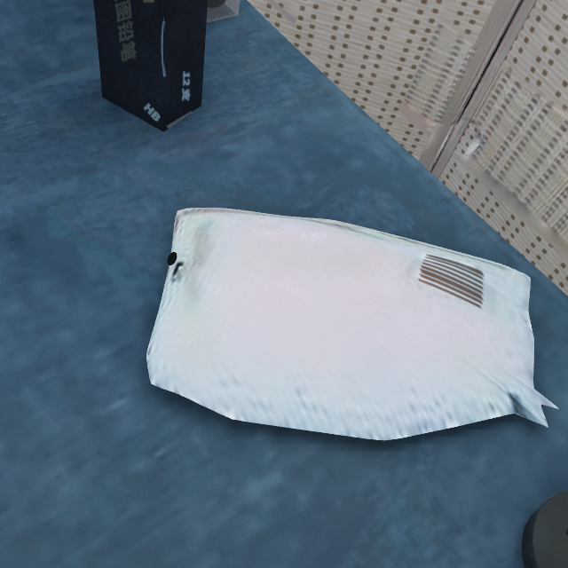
- Roughly how far is the spot at pixel column 264, row 295 from the spot at pixel column 312, row 372 in the actual scene? Roughly is fine.
- around 4 cm
- If I'm looking through this camera, how far away is the white plastic packet at pixel column 304, row 358? Roughly is fine.
- around 23 cm
- Is the spot at pixel column 528, row 376 at a shallower depth than the spot at pixel column 547, row 523?
- no
- I need the actual distance from the spot at pixel column 547, row 523 to the white plastic packet at pixel column 304, row 358, not the on-screen one. Roughly is fine.
- around 12 cm
- Which is closest to the camera between the spot at pixel column 257, row 404 and the spot at pixel column 209, row 218?
- the spot at pixel column 257, row 404
